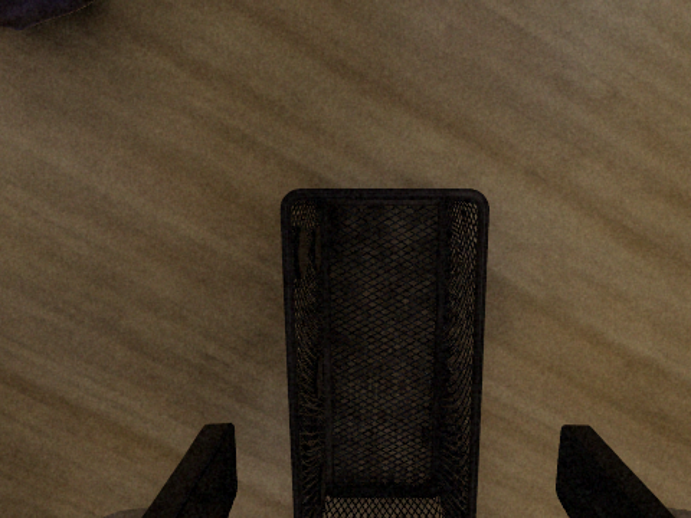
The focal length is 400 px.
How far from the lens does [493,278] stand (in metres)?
0.18

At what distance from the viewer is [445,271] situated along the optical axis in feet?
0.57

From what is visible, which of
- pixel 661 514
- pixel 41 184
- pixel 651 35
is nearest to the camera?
pixel 661 514

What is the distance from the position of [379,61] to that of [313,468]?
0.17 meters

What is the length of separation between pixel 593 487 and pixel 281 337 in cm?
13.4

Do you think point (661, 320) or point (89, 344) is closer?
point (661, 320)

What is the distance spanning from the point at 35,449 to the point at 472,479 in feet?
0.69

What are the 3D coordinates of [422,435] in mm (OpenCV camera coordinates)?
(37, 85, 189)

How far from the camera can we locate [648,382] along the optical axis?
7.10 inches

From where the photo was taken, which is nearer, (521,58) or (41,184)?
(521,58)

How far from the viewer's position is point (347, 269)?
0.594 ft

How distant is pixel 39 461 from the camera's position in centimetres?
20.9

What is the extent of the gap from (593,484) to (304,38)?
0.18 m

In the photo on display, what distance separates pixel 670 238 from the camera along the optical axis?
0.17 metres

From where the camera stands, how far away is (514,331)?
18.1cm

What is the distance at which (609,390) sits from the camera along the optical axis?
0.18m

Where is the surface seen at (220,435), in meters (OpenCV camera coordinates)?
(-0.030, 0.043, 0.099)

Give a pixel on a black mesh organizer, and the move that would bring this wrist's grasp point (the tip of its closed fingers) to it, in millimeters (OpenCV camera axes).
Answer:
(315, 438), offset (-27, 23, 45)
